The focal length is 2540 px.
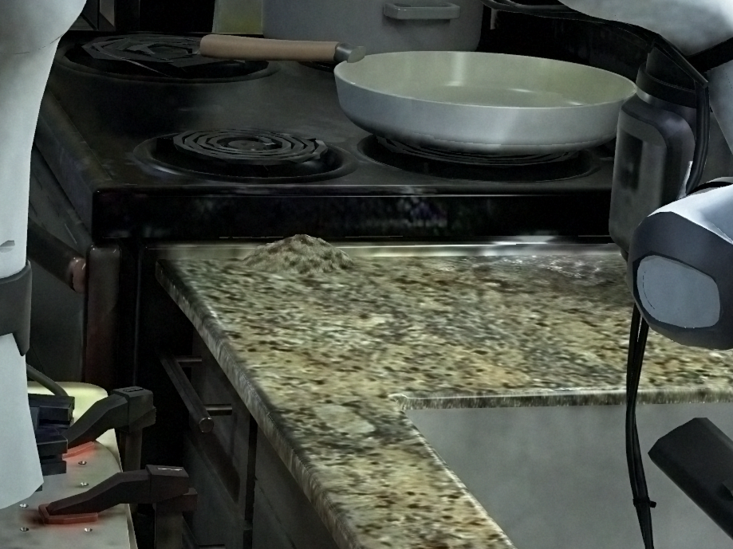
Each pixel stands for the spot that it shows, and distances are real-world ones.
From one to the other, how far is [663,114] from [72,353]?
1.879ft

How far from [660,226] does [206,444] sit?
612 mm

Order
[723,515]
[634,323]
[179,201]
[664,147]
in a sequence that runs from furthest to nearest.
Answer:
[179,201], [664,147], [634,323], [723,515]

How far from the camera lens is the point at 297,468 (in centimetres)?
166.2

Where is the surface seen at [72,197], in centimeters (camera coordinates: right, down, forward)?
(-25.8, -6.8, 222.7)

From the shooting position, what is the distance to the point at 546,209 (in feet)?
7.274

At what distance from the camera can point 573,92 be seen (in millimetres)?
2499

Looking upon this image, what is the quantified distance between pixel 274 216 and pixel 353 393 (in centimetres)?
38.4

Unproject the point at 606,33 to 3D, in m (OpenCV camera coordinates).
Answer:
(0.247, -0.248, 2.622)

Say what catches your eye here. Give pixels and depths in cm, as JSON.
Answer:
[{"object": "pale pan", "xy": [557, 122], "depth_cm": 228.0}]

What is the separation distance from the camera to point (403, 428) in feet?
5.680

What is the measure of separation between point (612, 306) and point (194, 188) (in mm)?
366

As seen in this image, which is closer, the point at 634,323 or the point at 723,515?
the point at 723,515

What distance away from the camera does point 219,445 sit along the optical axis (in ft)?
6.722

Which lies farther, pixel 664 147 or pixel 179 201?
pixel 179 201

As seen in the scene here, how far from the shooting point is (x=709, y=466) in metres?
1.583

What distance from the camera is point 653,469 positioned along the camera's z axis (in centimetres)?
186.8

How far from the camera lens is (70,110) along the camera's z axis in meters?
2.441
